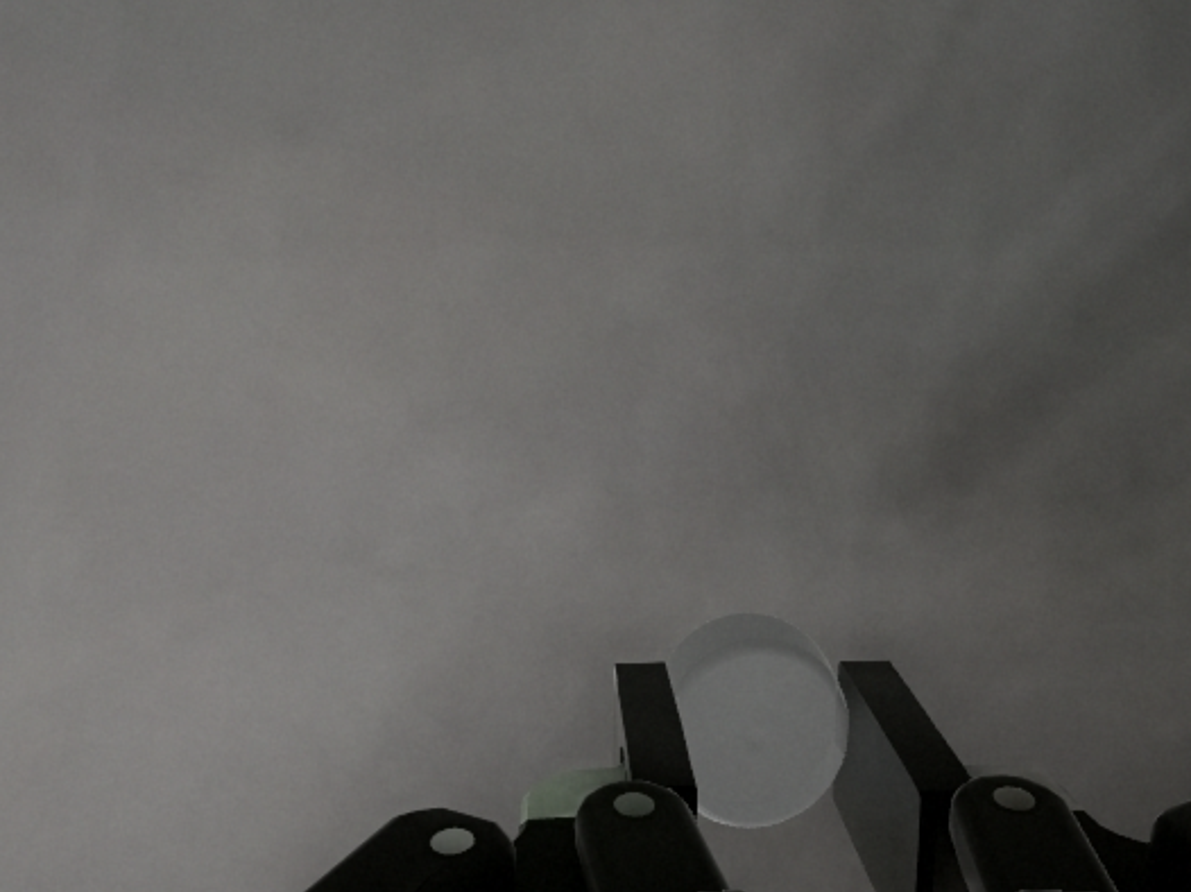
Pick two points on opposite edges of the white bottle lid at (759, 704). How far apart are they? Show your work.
Physical size ≈ 2.9 cm
Endpoints: (740, 614), (785, 819)
Size in pixels = √((785 - 740)² + (819 - 614)²) = 210 px
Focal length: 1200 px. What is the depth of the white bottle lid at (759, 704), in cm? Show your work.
Distance from the camera = focal length × physical size / size in pixels = 1200 × 2.9 / 210 = 16.6 cm
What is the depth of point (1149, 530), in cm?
20.1
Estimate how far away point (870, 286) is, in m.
0.19
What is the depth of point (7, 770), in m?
0.20
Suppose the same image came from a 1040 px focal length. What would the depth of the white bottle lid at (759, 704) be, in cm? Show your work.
Distance from the camera = focal length × physical size / size in pixels = 1040 × 2.9 / 210 = 14.4 cm
